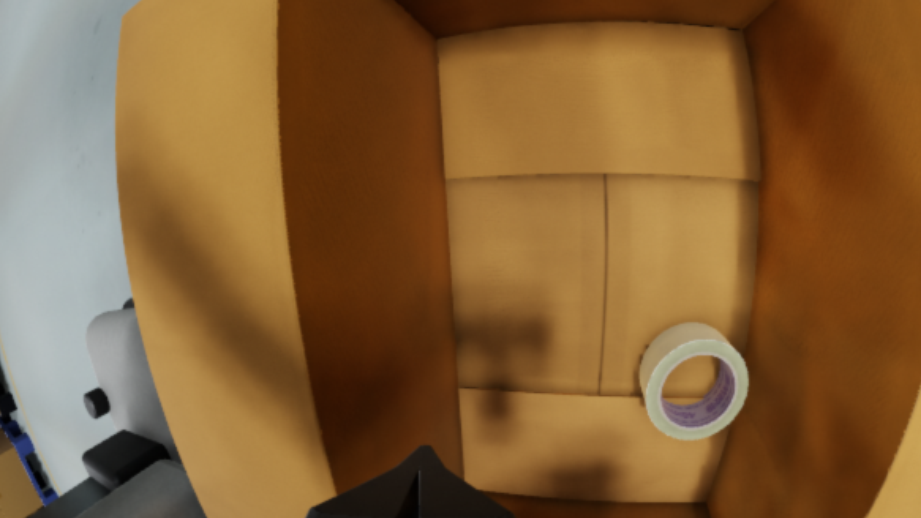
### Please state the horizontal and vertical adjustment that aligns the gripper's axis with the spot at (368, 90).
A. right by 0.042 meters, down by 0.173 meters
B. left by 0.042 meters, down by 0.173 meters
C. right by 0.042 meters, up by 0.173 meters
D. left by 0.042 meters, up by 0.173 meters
D. left by 0.042 meters, up by 0.173 meters

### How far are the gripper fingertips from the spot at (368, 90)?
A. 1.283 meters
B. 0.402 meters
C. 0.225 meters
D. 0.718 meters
C. 0.225 meters

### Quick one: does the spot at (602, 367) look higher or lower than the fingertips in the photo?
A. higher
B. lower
A. higher

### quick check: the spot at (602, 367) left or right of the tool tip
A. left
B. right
B. right

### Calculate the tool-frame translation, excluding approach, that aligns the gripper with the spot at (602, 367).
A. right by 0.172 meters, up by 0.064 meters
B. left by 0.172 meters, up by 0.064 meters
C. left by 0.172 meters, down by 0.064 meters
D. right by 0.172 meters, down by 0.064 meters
D. right by 0.172 meters, down by 0.064 meters

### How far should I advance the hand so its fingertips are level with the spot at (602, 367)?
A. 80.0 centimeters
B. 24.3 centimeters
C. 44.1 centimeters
B. 24.3 centimeters

